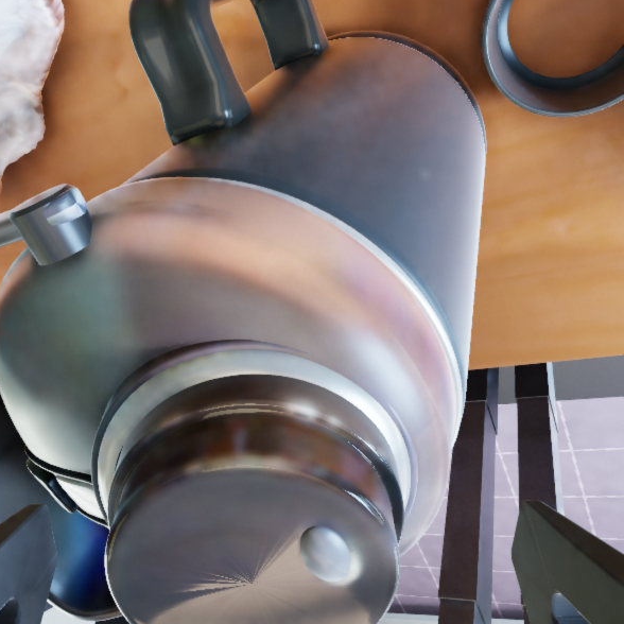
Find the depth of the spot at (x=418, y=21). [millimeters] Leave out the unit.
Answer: 283
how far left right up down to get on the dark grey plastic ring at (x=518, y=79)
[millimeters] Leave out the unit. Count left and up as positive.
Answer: (-117, 69)
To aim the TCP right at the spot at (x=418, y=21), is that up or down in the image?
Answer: up
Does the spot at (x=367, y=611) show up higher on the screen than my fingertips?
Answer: no
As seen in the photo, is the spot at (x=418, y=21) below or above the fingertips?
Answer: above
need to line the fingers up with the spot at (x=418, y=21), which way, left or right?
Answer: right
